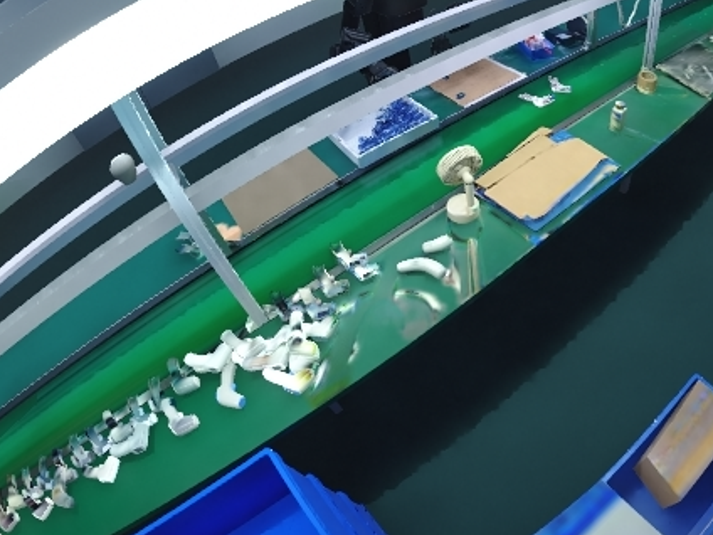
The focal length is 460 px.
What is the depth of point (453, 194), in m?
1.624
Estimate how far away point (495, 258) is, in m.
1.422
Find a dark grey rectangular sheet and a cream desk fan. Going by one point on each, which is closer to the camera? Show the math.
Dark grey rectangular sheet: at (703, 59), depth ≈ 205.2 cm
Cream desk fan: at (449, 172), depth ≈ 143.6 cm
Compare the depths: 143.6 < 205.2
Closer to the camera: cream desk fan
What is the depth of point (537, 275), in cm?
232.3
